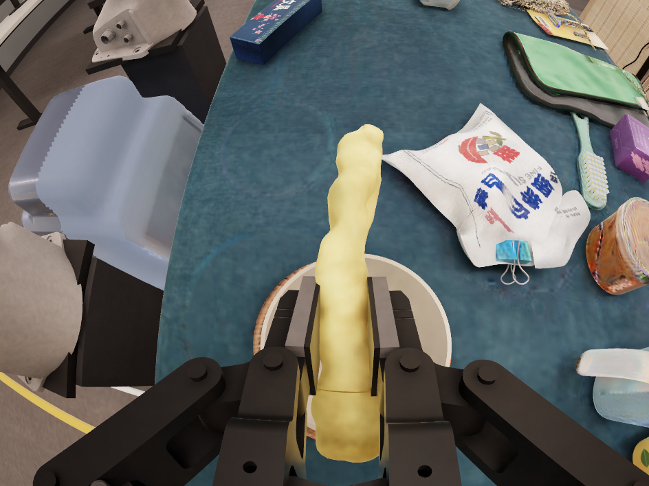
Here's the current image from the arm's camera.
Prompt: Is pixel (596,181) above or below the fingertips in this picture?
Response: above

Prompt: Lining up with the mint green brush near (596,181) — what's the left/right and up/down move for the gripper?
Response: 28 centimeters to the right, 0 centimeters up

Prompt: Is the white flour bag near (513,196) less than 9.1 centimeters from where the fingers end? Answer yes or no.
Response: no

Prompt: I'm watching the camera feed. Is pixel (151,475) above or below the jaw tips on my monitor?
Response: below

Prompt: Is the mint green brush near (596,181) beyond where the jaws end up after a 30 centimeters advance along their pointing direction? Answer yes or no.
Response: no

